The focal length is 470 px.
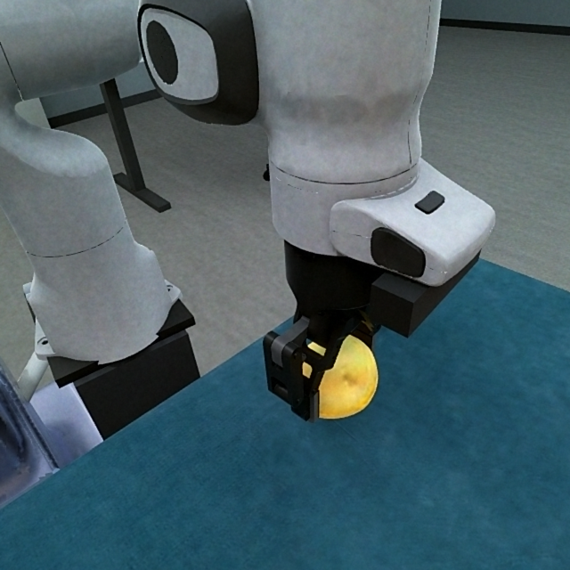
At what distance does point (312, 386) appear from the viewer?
1.129ft

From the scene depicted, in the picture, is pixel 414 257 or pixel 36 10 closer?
pixel 414 257

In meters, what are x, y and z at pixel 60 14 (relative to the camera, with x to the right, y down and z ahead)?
(-0.178, -0.214, 0.373)

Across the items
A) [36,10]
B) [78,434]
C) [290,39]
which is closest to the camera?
[290,39]

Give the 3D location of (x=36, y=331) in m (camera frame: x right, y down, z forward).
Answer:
(-0.309, 0.058, 0.588)

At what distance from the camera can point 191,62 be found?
0.808 feet

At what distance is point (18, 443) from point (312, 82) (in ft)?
1.97

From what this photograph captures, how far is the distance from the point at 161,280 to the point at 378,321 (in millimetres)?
387

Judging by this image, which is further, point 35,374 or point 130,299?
point 35,374

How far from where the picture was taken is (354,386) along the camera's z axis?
1.242 feet

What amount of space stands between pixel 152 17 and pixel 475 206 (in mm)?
202

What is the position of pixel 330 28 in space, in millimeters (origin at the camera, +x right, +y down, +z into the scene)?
(19, -108, 199)

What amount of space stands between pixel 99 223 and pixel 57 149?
7.8cm

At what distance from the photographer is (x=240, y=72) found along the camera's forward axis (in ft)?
0.77

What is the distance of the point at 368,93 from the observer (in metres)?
0.21

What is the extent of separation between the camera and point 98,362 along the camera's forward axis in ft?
1.78

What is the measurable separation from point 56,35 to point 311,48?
0.907 ft

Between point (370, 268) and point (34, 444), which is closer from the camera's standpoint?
point (370, 268)

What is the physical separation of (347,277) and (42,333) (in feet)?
1.49

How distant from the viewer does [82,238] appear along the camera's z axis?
47.0cm

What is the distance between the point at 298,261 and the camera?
29.6 cm

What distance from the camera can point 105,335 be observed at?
0.53 meters

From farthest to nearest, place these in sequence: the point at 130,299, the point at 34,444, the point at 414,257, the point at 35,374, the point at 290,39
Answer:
the point at 35,374 → the point at 34,444 → the point at 130,299 → the point at 414,257 → the point at 290,39
